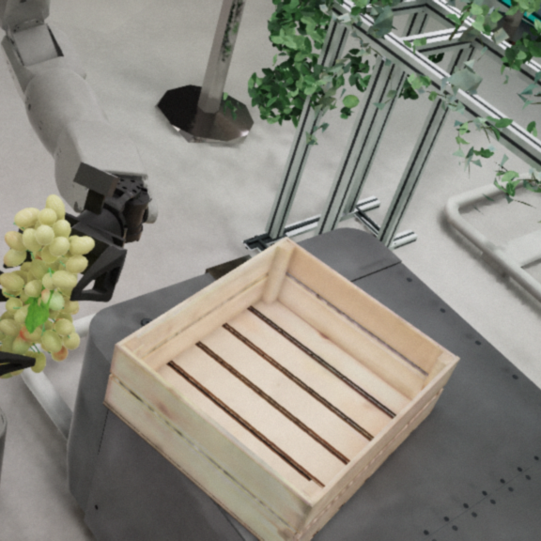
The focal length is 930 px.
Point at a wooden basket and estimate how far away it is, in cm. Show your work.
Location: (212, 403)
Opposite edges: (186, 299), (379, 466)
Size in pixels = sqrt((379 - 186)**2 + (466 - 299)**2) = 255 px
Actual size ~ 40.1 cm
Distance = focal length * actual size / size in pixels = 930 * 40.1 / 255 = 146.2 cm
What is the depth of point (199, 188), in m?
2.76
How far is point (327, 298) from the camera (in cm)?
166.7
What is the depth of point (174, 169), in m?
2.79
